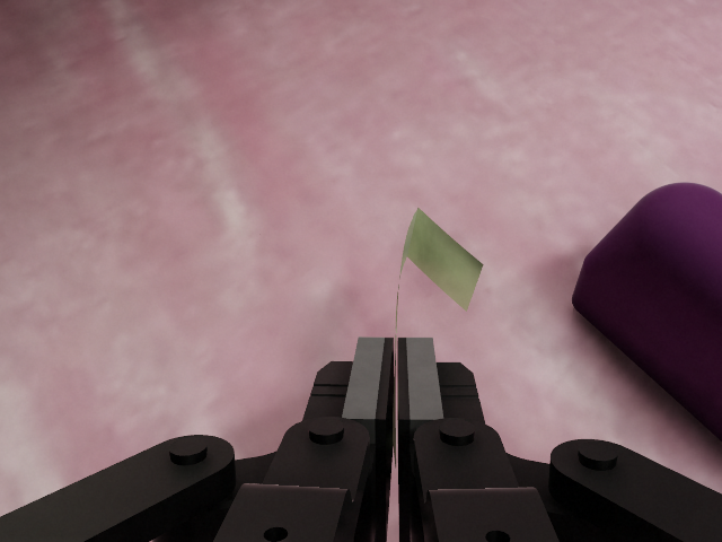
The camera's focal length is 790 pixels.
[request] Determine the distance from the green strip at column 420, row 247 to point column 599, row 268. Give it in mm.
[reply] Approximately 43 millimeters.
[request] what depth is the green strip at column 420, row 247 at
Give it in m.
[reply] Roughly 0.182 meters from the viewpoint.
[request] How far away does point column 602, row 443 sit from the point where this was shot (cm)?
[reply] 10.5 centimeters from the camera.
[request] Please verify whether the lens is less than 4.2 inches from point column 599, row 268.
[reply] No.
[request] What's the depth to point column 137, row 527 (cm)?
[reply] Approximately 9.4 centimeters.
